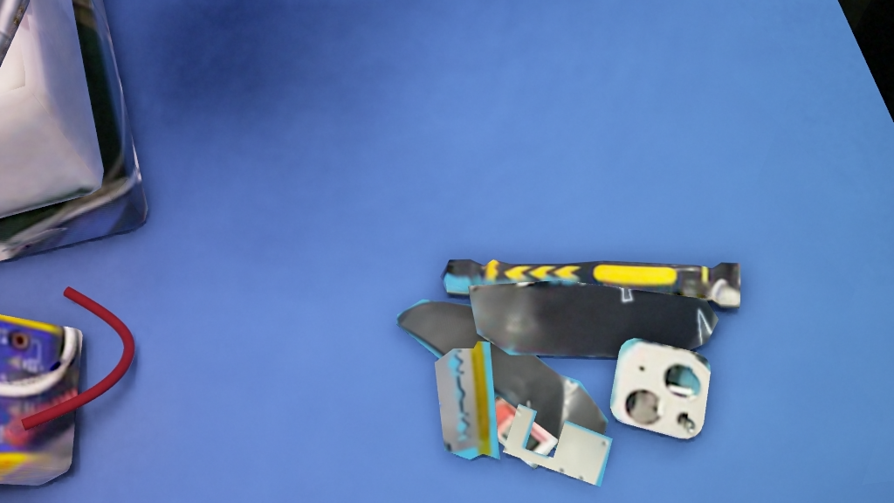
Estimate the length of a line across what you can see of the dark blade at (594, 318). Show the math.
Real size ≈ 9.6 cm
Edges: (474, 316), (717, 322)
Size in the image = √((717 − 474)² + (322 − 316)²) = 243 px
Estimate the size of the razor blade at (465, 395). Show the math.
Real size ≈ 4.5 cm
Edges: (462, 348), (471, 459)
Size in the image = √((471 − 462)² + (459 − 348)²) = 111 px
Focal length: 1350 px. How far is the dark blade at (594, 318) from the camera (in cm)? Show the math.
Distance = focal length × real size ÷ size in the image = 1350 × 9.6 ÷ 243 = 53.3 cm
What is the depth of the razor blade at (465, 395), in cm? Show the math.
Distance = focal length × real size ÷ size in the image = 1350 × 4.5 ÷ 111 = 54.7 cm
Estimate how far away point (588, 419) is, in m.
0.526
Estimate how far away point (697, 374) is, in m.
0.521
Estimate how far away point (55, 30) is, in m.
0.521
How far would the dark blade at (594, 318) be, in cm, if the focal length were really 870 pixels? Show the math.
Distance = focal length × real size ÷ size in the image = 870 × 9.6 ÷ 243 = 34.4 cm
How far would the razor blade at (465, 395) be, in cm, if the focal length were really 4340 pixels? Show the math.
Distance = focal length × real size ÷ size in the image = 4340 × 4.5 ÷ 111 = 175.9 cm
